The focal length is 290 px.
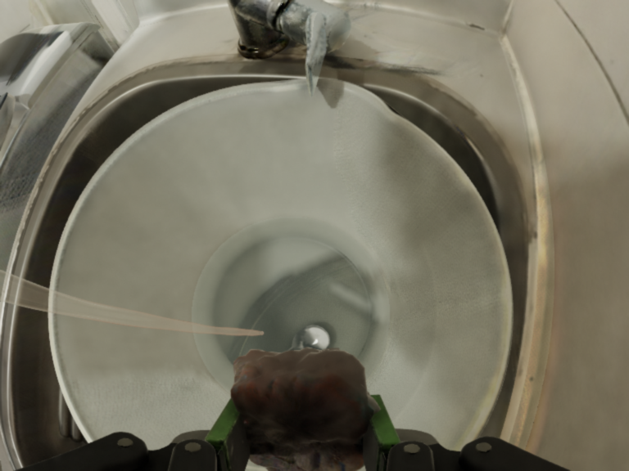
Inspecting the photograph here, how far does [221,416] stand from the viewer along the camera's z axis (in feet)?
0.259

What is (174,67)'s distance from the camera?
232mm

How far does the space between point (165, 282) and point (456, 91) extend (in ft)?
1.012

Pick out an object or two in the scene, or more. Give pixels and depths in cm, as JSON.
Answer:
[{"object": "grey metal tap", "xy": [314, 32], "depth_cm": 13.8}]

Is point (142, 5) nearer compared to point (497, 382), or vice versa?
point (497, 382)

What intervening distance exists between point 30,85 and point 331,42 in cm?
32.6

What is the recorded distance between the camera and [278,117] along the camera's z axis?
0.185 m

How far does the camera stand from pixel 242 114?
0.590 ft

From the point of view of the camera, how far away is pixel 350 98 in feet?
0.569

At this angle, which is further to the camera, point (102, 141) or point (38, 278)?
point (102, 141)

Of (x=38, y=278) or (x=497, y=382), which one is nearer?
(x=497, y=382)

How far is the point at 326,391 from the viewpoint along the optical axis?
0.258ft

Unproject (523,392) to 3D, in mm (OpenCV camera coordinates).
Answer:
(128, 96, 124)

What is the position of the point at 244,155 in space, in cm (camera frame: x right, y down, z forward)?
(-5.6, -6.4, 21.8)

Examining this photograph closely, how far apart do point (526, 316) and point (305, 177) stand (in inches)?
7.95

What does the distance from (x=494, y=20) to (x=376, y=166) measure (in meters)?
0.236

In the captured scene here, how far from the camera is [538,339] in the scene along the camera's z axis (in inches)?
5.18

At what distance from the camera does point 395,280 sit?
259 mm
